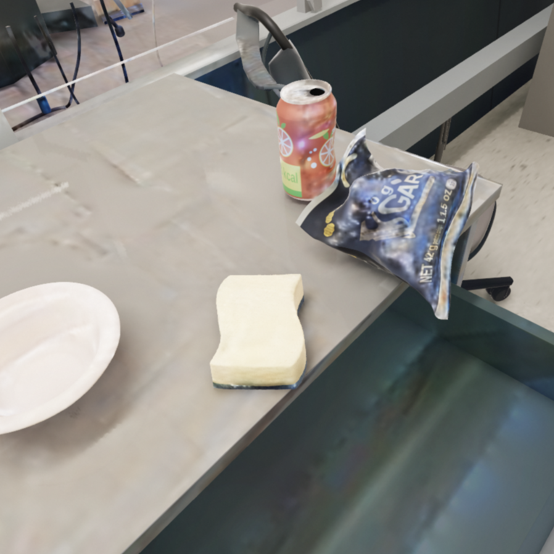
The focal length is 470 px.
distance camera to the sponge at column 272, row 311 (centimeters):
41
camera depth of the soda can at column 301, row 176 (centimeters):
54
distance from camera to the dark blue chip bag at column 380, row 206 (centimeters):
42
